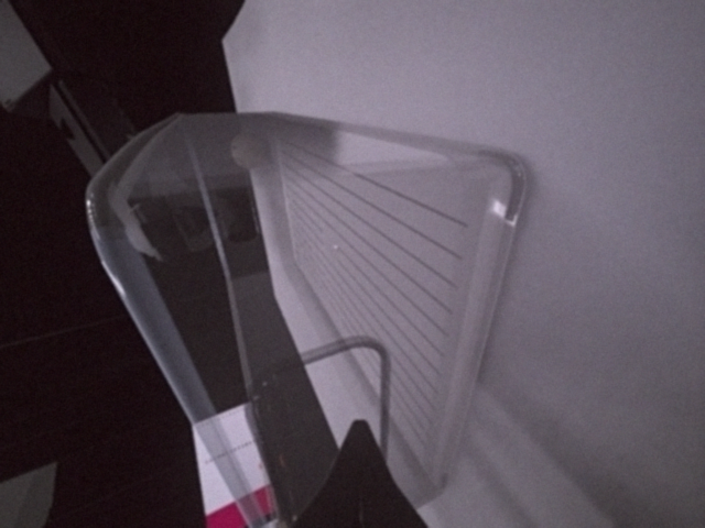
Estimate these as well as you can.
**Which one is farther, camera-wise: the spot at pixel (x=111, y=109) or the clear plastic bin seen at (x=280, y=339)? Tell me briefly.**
I think the spot at pixel (x=111, y=109).

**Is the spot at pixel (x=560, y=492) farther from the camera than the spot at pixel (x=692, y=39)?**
yes

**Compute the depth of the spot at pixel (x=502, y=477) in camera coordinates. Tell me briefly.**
Looks like 0.100m.

